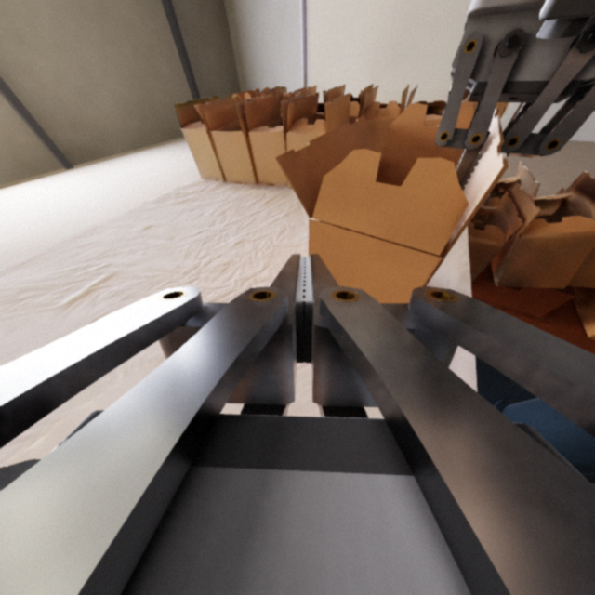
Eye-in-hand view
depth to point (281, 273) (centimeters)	7.1
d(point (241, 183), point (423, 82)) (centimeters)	79.0
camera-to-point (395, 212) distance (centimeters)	12.8
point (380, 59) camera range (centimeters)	73.4
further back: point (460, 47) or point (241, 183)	point (241, 183)
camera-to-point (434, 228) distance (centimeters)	12.0
